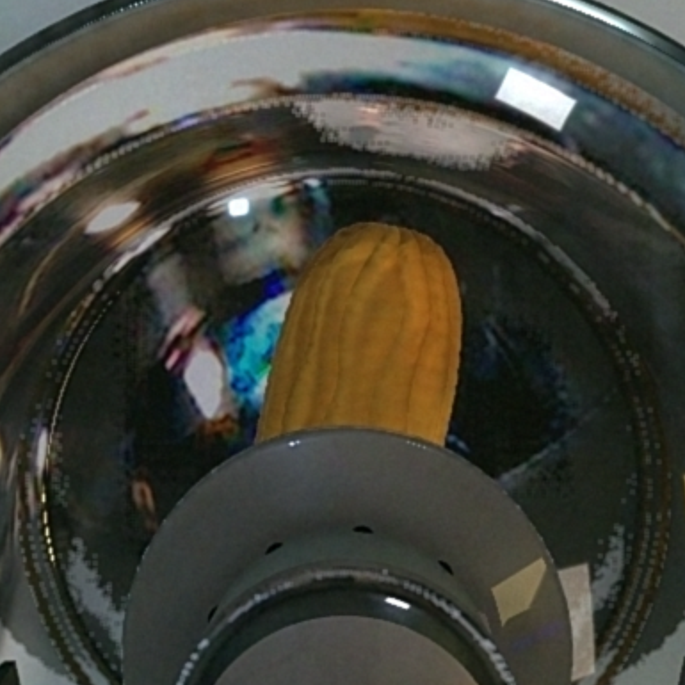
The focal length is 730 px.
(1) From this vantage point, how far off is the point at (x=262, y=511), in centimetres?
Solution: 11.0 centimetres.
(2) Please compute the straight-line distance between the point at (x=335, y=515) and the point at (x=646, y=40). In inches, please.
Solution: 4.0 inches.
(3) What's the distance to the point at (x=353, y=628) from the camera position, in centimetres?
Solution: 8.4 centimetres.
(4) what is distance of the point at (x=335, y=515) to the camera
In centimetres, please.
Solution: 10.8 centimetres.
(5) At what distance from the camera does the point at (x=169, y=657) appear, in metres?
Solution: 0.111 metres.
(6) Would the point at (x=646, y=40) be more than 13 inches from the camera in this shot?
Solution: No.
